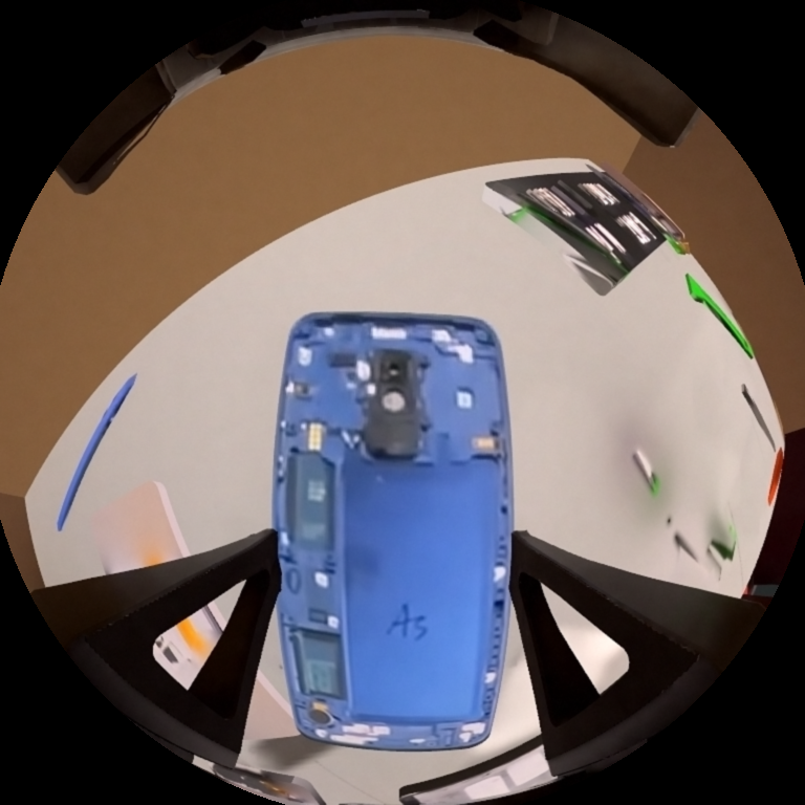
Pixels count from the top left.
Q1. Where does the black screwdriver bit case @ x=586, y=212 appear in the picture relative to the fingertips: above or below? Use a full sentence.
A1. In the picture, the black screwdriver bit case @ x=586, y=212 is above the fingertips.

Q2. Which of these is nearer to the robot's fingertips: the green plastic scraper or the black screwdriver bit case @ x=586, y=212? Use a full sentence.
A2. Measured against the green plastic scraper and the black screwdriver bit case, the gripper tips sit closer to the black screwdriver bit case.

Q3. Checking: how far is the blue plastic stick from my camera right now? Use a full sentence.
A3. Looking through the camera, the blue plastic stick is about 11.1 centimeters away.

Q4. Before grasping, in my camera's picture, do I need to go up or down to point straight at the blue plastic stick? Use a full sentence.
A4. Per the wrist feed, pointing the jaws at the blue plastic stick needs a move up.

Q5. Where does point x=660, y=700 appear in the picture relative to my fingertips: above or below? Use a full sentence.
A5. In the picture, point x=660, y=700 is below the fingertips.

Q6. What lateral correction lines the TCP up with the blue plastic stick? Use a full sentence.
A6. The side-to-side move that centers the gripper on the blue plastic stick is 18.2 centimeters to the left.

